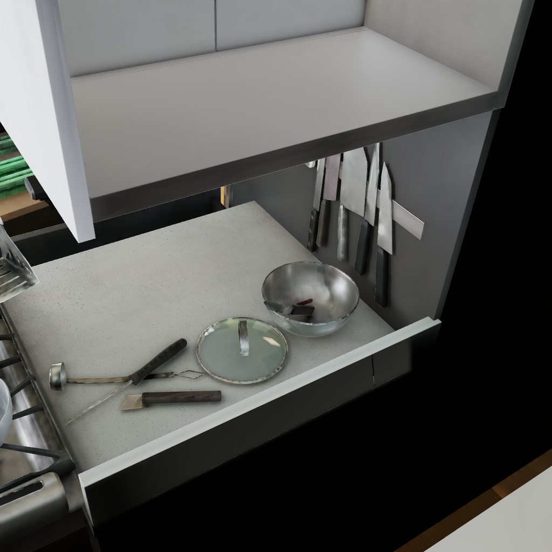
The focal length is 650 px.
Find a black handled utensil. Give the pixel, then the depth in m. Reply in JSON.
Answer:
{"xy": [140, 373], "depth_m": 1.161}

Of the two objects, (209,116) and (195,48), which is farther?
(195,48)

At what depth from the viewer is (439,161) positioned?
1063 millimetres

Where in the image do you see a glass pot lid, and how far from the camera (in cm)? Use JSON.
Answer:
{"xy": [239, 360], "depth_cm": 119.8}

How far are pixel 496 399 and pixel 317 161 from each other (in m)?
0.791

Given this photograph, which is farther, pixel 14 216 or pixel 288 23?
pixel 14 216

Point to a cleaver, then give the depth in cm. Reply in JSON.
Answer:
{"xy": [353, 196], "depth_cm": 128.4}

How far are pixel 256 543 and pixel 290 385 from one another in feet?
1.422

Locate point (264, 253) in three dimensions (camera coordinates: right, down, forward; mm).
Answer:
(-27, -52, 1496)

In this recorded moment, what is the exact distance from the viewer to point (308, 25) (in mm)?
1038

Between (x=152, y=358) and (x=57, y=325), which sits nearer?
(x=152, y=358)

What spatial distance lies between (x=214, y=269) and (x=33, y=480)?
2.045 ft

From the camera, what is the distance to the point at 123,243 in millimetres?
1498

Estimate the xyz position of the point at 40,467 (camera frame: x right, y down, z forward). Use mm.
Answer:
(-384, 312, 1053)

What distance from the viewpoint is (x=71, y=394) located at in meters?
1.145

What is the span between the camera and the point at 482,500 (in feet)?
6.700

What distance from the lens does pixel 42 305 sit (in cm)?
132.2

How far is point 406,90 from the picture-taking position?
0.893m

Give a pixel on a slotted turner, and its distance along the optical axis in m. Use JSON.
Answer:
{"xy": [7, 245], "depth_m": 0.759}

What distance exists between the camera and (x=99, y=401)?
1.115 m

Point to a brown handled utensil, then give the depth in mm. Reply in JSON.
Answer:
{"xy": [193, 398], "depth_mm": 1135}

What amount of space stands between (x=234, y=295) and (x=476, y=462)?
95.1 cm
